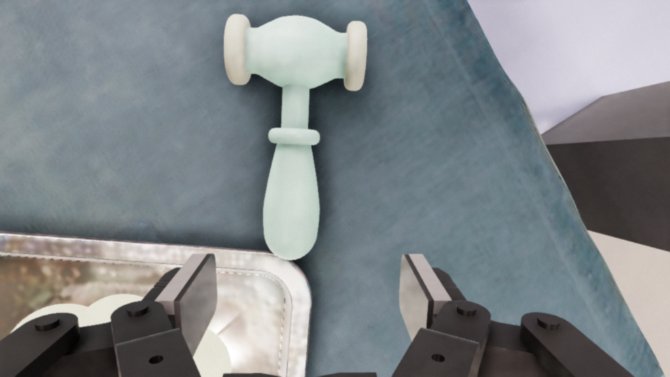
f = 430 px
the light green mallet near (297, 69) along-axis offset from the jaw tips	7 cm.
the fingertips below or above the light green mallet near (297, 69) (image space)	Below.
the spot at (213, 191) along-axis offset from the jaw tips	9 cm.
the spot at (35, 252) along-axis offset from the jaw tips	8 cm.
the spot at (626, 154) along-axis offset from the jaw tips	28 cm.
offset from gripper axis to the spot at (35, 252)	15 cm to the left / 2 cm down.
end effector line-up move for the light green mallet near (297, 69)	1 cm to the left / 8 cm up.
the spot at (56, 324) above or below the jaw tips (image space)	Below.
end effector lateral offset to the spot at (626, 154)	31 cm to the right.
